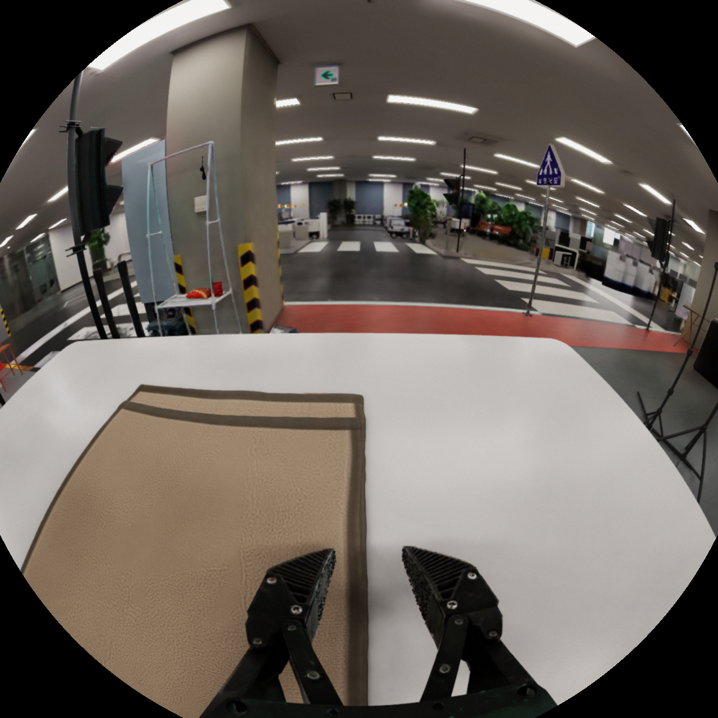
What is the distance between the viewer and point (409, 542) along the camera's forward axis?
0.171 metres

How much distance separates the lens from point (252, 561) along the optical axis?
148 mm

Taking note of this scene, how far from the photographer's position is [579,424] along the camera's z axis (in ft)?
0.854

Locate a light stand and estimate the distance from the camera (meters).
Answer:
(661, 438), 0.869 meters

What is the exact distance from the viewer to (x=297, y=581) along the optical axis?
0.098 meters

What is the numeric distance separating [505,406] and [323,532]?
24.9 cm

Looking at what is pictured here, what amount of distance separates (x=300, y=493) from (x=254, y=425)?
9.8cm

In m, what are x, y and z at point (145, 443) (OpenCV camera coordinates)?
(-0.233, 0.092, 0.228)

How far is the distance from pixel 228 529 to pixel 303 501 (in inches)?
2.61

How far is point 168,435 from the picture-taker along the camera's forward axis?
24.3 centimetres

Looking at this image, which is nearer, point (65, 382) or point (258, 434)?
point (258, 434)

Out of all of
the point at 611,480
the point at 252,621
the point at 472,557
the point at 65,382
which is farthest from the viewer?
the point at 65,382

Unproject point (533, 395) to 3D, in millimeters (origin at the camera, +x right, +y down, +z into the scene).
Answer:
(232, 48, 315)

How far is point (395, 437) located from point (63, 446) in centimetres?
43.4

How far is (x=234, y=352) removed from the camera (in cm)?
40.3

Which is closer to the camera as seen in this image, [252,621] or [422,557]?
[252,621]

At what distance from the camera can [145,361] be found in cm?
37.7

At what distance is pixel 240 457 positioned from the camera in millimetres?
230

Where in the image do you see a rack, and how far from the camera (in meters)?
(203, 303), 1.665 meters
